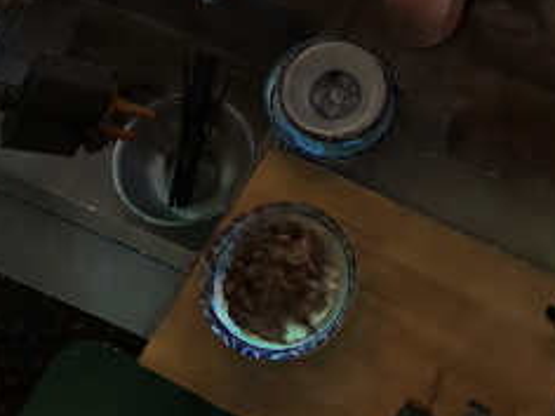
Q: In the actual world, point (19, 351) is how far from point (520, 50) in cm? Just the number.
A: 133.0
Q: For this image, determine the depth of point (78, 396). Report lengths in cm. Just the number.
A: 143.6
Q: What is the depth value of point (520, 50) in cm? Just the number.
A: 85.5
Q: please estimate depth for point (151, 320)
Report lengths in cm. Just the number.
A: 89.4
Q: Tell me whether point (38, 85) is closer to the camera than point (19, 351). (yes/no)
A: Yes
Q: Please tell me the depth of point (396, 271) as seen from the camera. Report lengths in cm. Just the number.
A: 84.4
